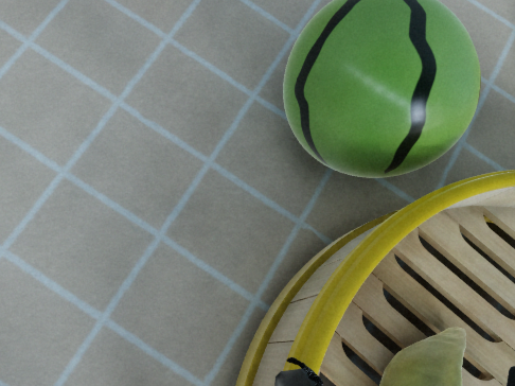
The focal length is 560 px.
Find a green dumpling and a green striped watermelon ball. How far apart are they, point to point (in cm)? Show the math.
Green dumpling: pixel (429, 371), depth ≈ 18.6 cm
Green striped watermelon ball: pixel (360, 95), depth ≈ 19.1 cm
Offset across the image ≈ 9.5 cm
Depth offset = 19.1 − 18.6 = 0.5 cm
Straight-line distance = √(offset across the image² + depth offset²) = √(9.5² + 0.5²) = 9.5 cm
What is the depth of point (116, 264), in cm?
22.2
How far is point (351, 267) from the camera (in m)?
0.175
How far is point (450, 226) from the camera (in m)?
0.224
